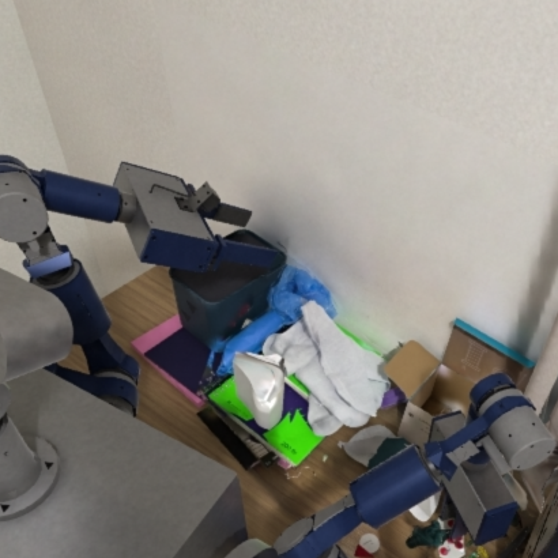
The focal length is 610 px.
1. Tell me the distance from the camera to the dark crate at (252, 297). Use centimeters. Round it. Say it as you would aloud.
One hundred eleven centimetres.
2. Determine the distance from the green spiral notebook at (289, 445) to pixel (321, 308). Use centimeters. Round it. Say it as you would aloud.
Twenty-five centimetres.
3. The glossy white packaging at (251, 368) or pixel (166, 132): which one is nearer the camera?
The glossy white packaging at (251, 368).
4. Along the viewing direction, how far away is the green spiral notebook at (289, 445) in centimeters? Round it. Say it as you would aloud.
Ninety-six centimetres.
5. Find the real distance, not the image one, between the dark crate at (252, 297) and the glossy white packaging at (251, 368). Use centimeters. Round it. Say it as you would aloud.
Nineteen centimetres.
6. Give the depth of pixel (414, 214) relative to the camera. Use centimeters. Round it. Say it as you would aloud.
Ninety centimetres.
7. Work out whether pixel (531, 192) or pixel (321, 308) is the more distant one.
Pixel (321, 308).
8. Guess how far pixel (501, 206) is from the lens. Use centimeters. Round it. Say it as you would aloud.
Seventy-eight centimetres.
